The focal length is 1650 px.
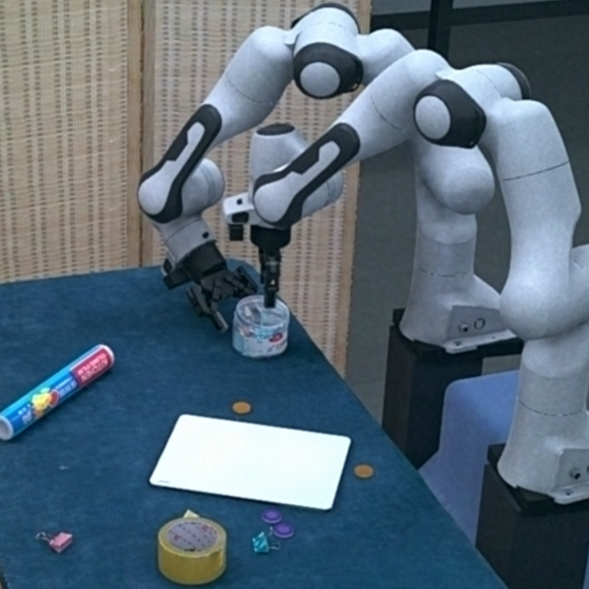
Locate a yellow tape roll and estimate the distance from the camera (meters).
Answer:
(170,535), 2.474 meters

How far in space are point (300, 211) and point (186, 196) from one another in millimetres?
305

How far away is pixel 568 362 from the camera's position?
2576 mm

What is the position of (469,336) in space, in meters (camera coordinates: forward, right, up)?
(3.097, 0.329, -0.078)

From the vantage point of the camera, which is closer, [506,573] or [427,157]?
[506,573]

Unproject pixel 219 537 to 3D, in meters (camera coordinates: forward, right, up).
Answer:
(2.454, -0.111, -0.362)

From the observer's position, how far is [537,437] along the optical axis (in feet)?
8.627

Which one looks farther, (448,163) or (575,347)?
(448,163)

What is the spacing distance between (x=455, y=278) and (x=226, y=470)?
617mm

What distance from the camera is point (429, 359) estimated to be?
306.8 centimetres

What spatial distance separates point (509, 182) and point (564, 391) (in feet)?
1.129

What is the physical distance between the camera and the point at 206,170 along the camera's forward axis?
3060 millimetres

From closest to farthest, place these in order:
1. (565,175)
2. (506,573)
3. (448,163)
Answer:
(565,175) < (506,573) < (448,163)

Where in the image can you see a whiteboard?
(255,463)

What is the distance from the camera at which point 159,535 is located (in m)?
2.449

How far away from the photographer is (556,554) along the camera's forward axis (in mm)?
2715

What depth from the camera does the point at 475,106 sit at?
2.498 m

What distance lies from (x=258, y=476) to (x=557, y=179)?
68.3 cm

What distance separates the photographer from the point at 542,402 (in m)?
2.601
